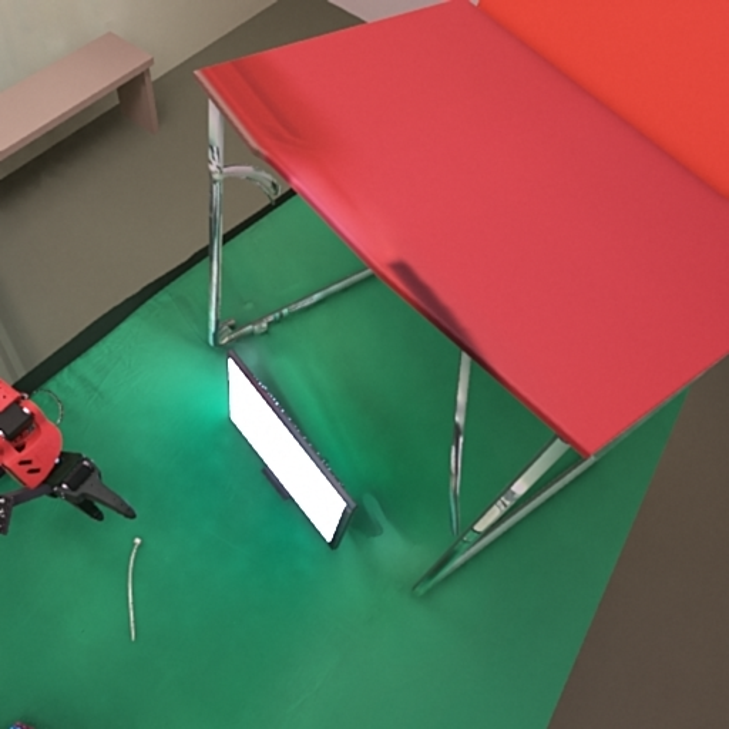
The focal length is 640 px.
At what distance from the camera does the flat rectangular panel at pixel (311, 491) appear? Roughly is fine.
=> 80 centimeters.
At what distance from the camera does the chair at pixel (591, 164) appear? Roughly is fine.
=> 63 centimeters.
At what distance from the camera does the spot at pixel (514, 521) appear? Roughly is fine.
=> 91 centimeters.
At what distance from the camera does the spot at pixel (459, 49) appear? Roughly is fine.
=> 70 centimeters.
